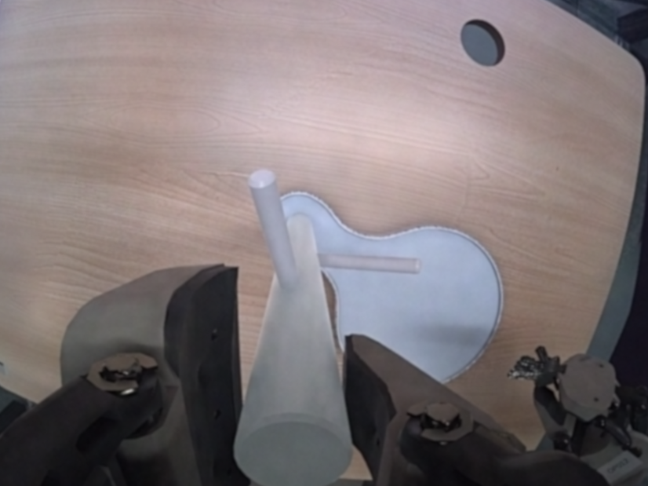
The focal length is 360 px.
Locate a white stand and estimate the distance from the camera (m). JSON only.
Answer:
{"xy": [448, 279], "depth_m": 0.317}

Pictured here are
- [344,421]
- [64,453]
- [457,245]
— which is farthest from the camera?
[457,245]

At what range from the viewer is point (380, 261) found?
6.14 inches

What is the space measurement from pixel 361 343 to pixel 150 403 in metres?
0.050

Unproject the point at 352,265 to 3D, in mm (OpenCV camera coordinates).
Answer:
(13, 10, 164)

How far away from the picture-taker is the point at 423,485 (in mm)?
36

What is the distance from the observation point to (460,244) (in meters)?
0.311

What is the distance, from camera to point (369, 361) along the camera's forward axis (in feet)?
0.220

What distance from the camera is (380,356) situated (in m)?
0.069

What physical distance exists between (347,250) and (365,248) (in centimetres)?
1.6

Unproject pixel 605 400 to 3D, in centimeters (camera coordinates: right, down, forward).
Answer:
(19.0, 10.2, 17.0)

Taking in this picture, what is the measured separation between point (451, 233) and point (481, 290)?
68 millimetres

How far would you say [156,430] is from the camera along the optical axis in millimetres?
33

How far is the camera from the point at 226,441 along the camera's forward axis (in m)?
0.067

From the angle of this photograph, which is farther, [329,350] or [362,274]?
[362,274]

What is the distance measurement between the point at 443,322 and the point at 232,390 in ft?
0.967

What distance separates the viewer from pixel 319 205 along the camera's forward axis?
29.6 centimetres

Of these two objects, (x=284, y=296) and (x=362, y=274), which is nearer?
(x=284, y=296)
